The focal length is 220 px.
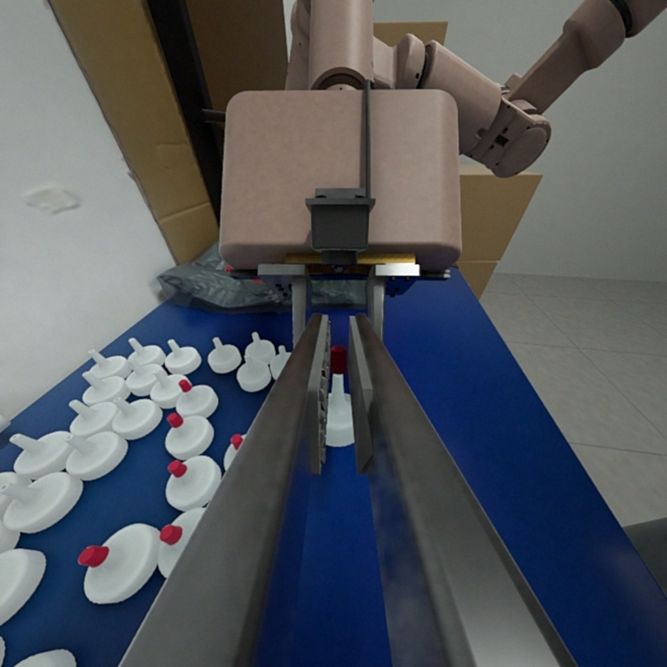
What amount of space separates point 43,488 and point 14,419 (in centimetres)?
12.0

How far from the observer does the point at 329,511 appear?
0.521 feet

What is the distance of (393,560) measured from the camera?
1.11 inches

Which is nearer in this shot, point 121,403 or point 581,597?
point 581,597

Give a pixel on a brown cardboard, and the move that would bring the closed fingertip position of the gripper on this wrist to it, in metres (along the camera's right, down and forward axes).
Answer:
(170, 188), offset (-0.268, -0.240, 0.271)

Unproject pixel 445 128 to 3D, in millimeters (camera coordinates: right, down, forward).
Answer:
(64, -117, 127)

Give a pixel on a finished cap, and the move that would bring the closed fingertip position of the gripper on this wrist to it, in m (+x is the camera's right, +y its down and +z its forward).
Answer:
(126, 579), offset (-0.118, 0.134, 0.031)

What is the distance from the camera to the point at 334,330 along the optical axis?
12.18 inches

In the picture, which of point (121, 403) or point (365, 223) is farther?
point (121, 403)

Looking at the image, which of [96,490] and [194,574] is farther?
[96,490]

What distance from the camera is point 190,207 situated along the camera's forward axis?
1.333ft

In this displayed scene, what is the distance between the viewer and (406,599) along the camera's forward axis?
2.3 centimetres

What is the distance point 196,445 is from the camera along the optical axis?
18.0 centimetres

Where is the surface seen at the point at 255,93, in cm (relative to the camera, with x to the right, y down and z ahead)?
(-4.6, -14.1, 13.1)

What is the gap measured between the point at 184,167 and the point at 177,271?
0.193 metres

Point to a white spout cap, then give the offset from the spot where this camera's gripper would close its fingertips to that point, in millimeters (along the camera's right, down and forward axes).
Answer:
[183,356], offset (-171, 22, 157)

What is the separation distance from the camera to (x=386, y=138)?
0.126 meters

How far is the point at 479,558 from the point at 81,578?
0.785 ft

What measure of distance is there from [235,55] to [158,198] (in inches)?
14.97

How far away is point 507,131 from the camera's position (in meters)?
0.275
